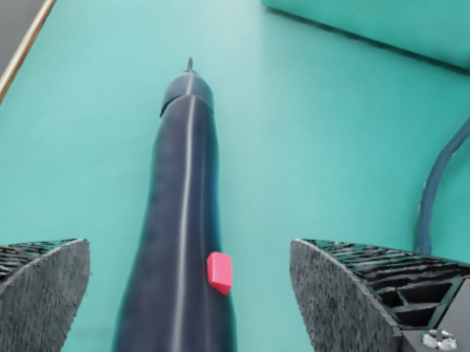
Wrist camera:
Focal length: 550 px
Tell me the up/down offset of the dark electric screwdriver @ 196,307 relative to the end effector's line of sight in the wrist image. 21 mm down
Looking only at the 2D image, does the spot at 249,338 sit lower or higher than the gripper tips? lower
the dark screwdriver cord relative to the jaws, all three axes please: 111 mm right / 9 mm up / 101 mm forward
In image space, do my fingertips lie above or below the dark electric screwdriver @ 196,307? above
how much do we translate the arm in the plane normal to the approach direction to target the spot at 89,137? 56 mm left / 15 mm up
